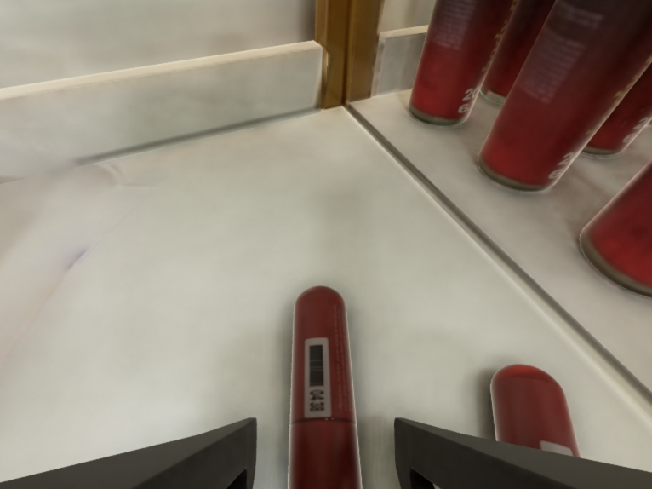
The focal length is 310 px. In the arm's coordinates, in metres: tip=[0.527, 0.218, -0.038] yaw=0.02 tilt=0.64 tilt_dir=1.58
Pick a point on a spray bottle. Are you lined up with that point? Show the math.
Spray bottle: pixel (614, 2)
Spot straight below the gripper: (323, 447)
Gap right in the image ≈ 0.115 m
Gap up in the image ≈ 0.133 m
Image right, in the arm's axes = (cos(yaw), sin(yaw)) = (cos(0.02), sin(0.02)) = (1.000, 0.020)
Image up, in the arm's axes = (-sin(yaw), cos(yaw)) = (-0.020, 1.000)
Move = gap right · image right + gap up · image up = 0.115 · (1.000, 0.020) + 0.133 · (-0.020, 1.000) = (0.112, 0.135) m
New position = tip + move = (0.527, 0.218) + (0.112, 0.135) = (0.639, 0.353) m
Distance to move = √(0.112² + 0.135²) = 0.175 m
Lined up (within 0.02 m)? 0.175 ≥ 0.02, so no
